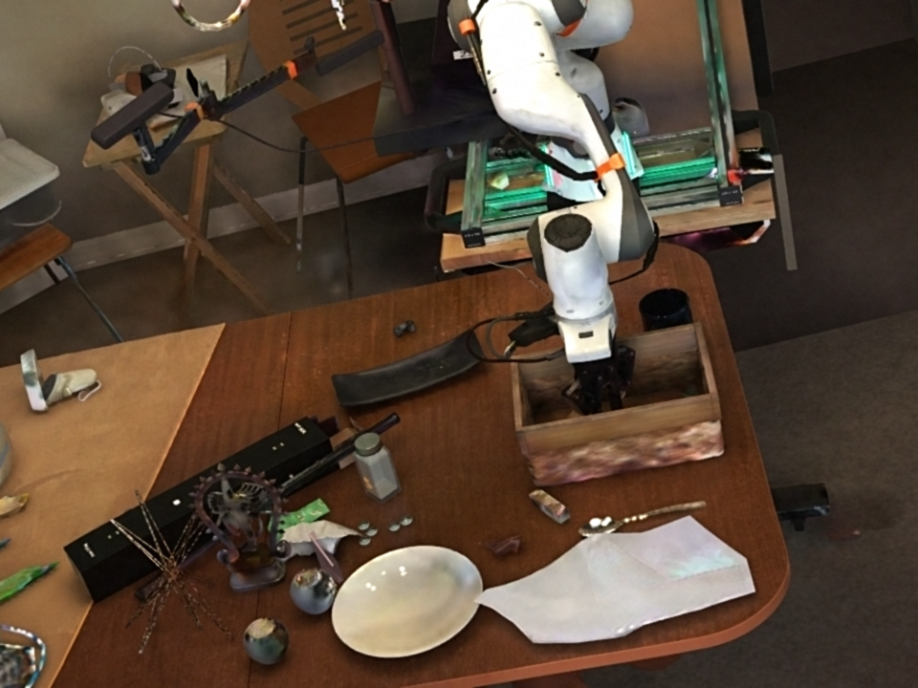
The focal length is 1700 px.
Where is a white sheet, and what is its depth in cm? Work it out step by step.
Position in the image: (671, 558)
Endpoints: (508, 619), (727, 544)
Size in the image = sqrt((727 - 508)^2 + (619 - 544)^2) = 231 px
Physical size ≈ 32.6 cm
Distance = focal length * physical size / size in the image = 1700 * 32.6 / 231 = 239.9 cm
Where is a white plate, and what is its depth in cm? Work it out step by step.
Position in the image: (436, 583)
Endpoints: (333, 626), (480, 577)
Size in the image = sqrt((480 - 333)^2 + (626 - 577)^2) = 155 px
Physical size ≈ 21.9 cm
Distance = focal length * physical size / size in the image = 1700 * 21.9 / 155 = 240.2 cm
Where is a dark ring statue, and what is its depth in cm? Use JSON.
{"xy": [246, 572], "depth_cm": 253.1}
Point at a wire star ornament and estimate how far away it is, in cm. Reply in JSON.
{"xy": [157, 615], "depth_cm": 243.7}
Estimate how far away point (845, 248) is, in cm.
428.2
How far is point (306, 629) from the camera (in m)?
2.446
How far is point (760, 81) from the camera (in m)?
3.312
